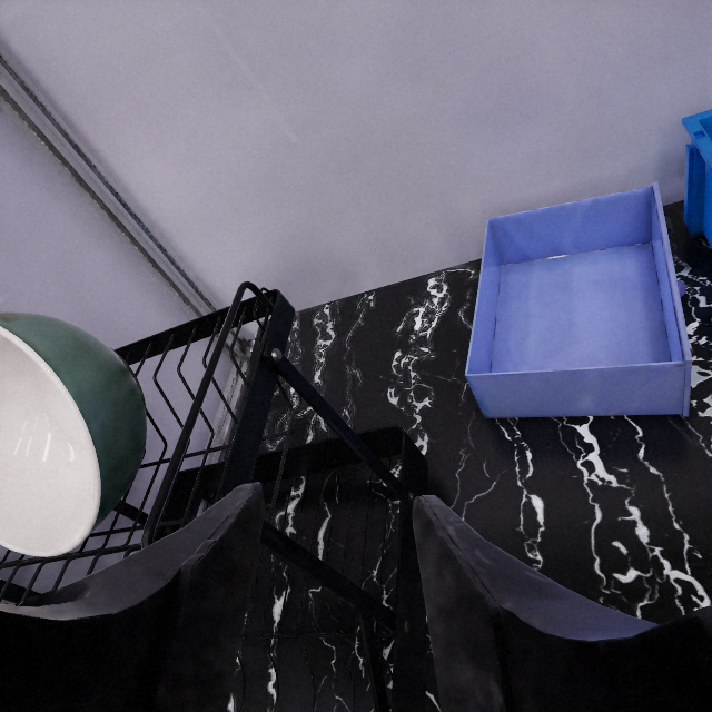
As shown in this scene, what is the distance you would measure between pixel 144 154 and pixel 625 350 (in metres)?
0.554

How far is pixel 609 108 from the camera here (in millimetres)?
522

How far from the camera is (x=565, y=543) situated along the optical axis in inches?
15.49

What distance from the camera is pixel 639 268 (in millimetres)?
529

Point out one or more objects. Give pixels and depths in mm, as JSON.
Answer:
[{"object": "lavender open box", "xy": [601, 280], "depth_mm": 539}, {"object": "black rack", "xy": [251, 467], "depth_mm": 256}]

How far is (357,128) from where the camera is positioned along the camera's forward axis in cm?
55.0

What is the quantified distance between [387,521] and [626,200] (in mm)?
399

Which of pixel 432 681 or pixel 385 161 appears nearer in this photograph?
pixel 432 681

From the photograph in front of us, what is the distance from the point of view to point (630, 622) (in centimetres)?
6.5

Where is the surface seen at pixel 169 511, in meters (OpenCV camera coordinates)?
(-0.197, 0.164, 0.537)

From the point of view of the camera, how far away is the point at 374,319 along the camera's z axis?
0.658m

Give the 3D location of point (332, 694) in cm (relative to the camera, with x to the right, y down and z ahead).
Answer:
(-1.8, 26.1, 39.2)

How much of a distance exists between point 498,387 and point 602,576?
0.162 meters

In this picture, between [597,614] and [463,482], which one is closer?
[597,614]

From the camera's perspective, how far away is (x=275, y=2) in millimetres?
468

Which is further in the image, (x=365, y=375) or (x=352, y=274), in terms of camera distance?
(x=352, y=274)

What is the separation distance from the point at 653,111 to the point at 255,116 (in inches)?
16.30

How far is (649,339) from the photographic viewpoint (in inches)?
18.57
